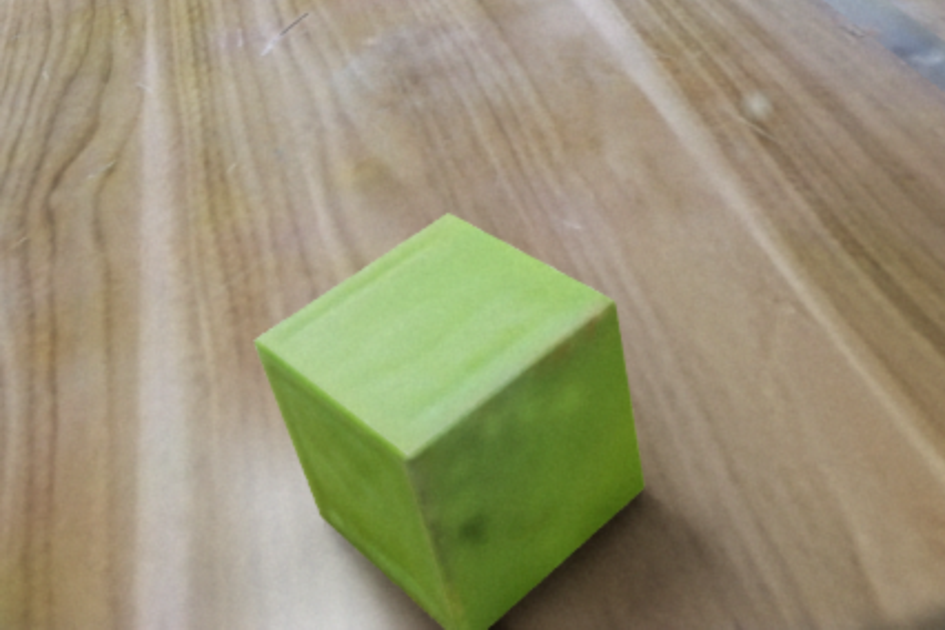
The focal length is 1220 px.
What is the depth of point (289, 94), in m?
0.467
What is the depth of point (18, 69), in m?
0.532
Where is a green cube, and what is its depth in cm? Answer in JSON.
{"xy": [427, 458], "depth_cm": 21.9}
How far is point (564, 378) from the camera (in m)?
0.239
